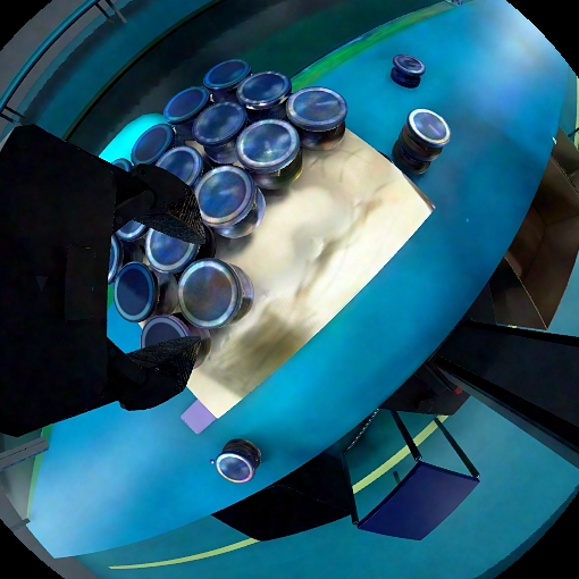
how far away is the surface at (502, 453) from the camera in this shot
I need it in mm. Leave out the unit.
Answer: 834
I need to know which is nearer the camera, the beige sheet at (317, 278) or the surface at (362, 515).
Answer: beige sheet at (317, 278)
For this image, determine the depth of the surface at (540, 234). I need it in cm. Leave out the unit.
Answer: 84.6
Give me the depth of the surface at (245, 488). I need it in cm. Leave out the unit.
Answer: 33.1
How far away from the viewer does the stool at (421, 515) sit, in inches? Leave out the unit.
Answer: 18.3
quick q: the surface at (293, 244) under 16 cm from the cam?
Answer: Nope.
